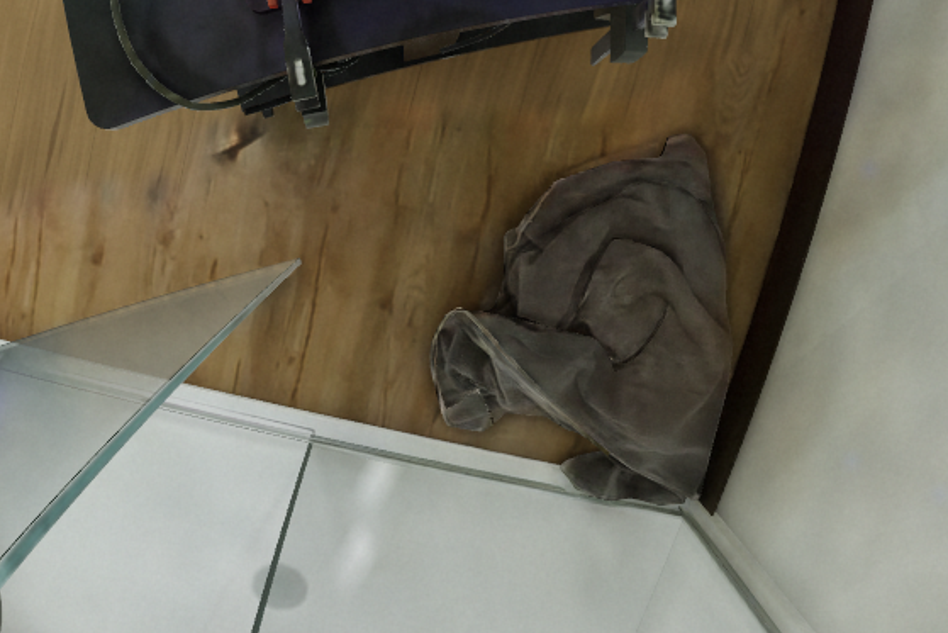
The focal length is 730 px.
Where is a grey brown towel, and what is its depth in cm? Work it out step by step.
Position in the image: (643, 345)
Opposite edges: (568, 176), (591, 495)
Size in the image = √((591 - 568)² + (495 - 176)²) = 320 px
Physical size ≈ 57.0 cm
Distance from the camera = focal length × physical size / size in the image = 730 × 57.0 / 320 = 130.0 cm
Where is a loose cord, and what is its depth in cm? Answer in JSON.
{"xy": [251, 95], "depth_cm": 46.7}
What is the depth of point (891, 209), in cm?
96.0
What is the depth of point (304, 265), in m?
1.215
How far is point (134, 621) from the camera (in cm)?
139.7
